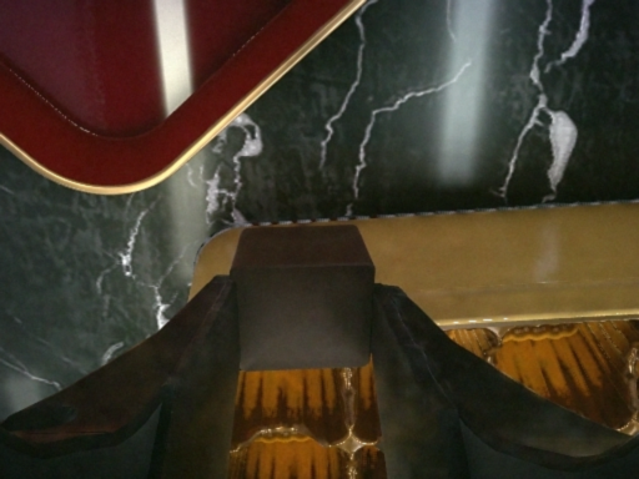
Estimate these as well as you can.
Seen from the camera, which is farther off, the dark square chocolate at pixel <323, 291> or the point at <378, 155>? point at <378, 155>
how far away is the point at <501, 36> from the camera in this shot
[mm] 215
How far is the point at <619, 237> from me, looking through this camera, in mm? 224
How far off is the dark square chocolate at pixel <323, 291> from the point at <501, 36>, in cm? 11.3
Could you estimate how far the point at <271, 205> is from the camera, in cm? 24.3
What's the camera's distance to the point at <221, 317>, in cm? 12.2
